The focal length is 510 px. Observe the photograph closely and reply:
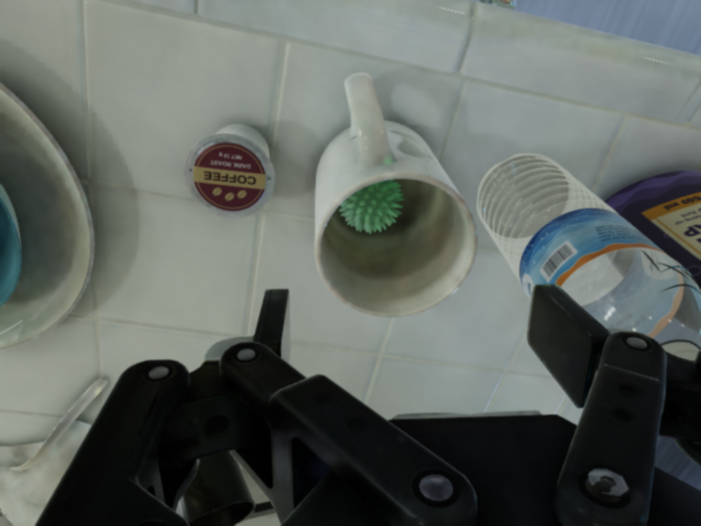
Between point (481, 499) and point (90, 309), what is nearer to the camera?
point (481, 499)

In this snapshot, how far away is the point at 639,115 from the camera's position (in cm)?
33.1

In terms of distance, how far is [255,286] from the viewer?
381mm

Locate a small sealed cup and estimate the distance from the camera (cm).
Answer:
(239, 189), 29.2 cm

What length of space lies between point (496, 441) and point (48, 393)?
438 mm

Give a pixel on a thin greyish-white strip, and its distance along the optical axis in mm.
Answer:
(97, 385), 413 mm

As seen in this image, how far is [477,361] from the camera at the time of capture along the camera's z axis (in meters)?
0.431

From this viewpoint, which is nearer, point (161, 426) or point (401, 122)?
point (161, 426)

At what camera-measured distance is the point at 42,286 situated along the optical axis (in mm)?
357

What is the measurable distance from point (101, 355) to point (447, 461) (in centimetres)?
38.7

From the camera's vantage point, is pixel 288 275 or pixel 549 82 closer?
pixel 549 82

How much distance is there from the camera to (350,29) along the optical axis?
294 millimetres

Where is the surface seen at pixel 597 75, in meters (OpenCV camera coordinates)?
(0.152, -0.116, 0.314)

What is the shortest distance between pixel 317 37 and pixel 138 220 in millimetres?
170

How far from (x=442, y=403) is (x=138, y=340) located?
0.263 m

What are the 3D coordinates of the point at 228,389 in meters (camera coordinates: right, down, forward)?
(-0.027, 0.028, 0.113)

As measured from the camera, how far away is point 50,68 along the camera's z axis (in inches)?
11.69

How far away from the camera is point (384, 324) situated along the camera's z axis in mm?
406

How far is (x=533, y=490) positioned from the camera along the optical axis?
81mm
